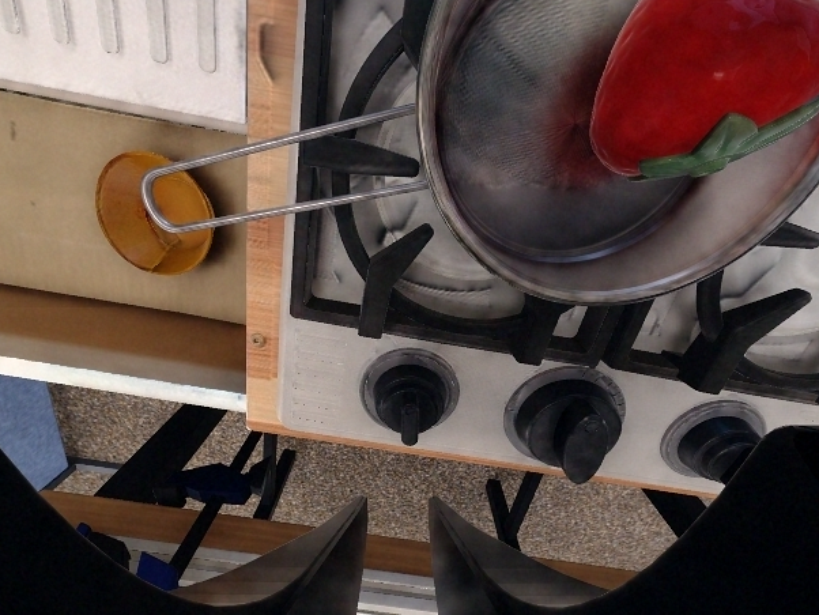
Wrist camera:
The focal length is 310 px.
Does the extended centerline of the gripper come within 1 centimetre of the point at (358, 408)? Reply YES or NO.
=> NO
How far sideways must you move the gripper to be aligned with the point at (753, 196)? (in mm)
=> The lateral move that lines the hand up with the point at (753, 196) is 92 millimetres right.
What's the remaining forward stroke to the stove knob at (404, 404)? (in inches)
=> Only counting the approach direction, the stove knob at (404, 404) is forward of the fingertip plane by 1.3 inches.
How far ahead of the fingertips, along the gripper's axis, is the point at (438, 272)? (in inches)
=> Only counting the approach direction, the point at (438, 272) is forward of the fingertip plane by 2.0 inches.
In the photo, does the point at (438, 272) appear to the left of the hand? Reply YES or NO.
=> NO
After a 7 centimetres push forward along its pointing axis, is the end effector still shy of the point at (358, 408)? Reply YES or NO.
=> NO
